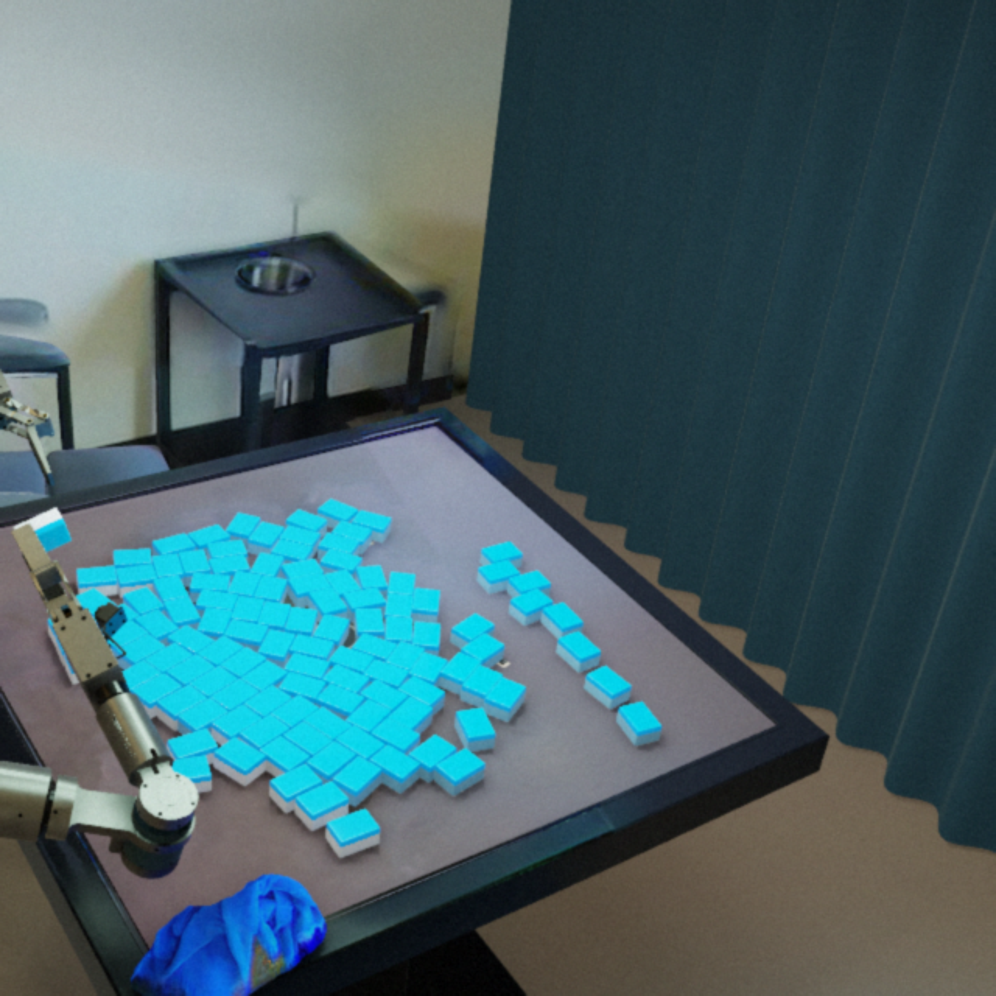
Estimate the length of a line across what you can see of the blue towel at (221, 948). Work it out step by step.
True size ≈ 20.0 cm
Edges: (130, 987), (317, 908)
Apparent size = √((317 − 130)² + (987 − 908)²) = 203 px
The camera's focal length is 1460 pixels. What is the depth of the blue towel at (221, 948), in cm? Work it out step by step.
Distance from the camera = focal length × true size / apparent size = 1460 × 20.0 / 203 = 143.8 cm
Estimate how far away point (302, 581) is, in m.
2.028
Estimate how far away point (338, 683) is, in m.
1.854
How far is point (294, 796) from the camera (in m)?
1.683
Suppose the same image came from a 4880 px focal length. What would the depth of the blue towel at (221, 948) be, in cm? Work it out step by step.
Distance from the camera = focal length × true size / apparent size = 4880 × 20.0 / 203 = 480.8 cm
